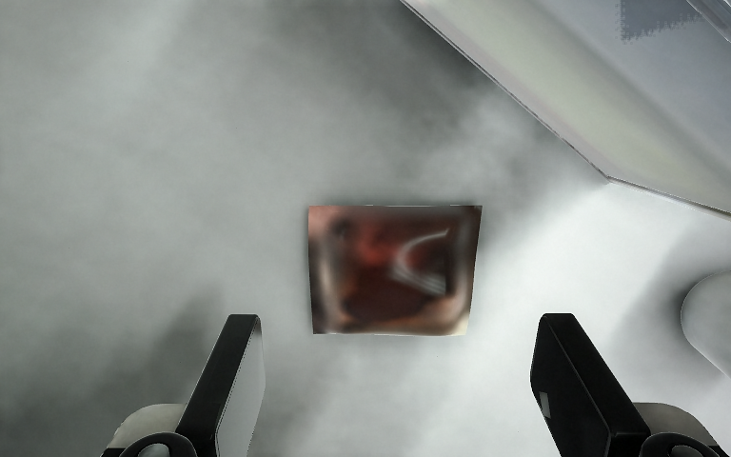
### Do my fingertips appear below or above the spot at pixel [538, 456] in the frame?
above

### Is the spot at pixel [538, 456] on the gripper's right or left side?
right

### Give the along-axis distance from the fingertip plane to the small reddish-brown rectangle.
1.4 inches

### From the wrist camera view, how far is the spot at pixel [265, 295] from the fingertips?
2.7 inches

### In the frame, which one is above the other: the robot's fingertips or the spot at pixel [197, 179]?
the spot at pixel [197, 179]

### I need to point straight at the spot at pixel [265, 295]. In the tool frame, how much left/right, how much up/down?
left: 1.7 inches, down: 0.7 inches

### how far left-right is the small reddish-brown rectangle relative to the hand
right: 0.4 inches

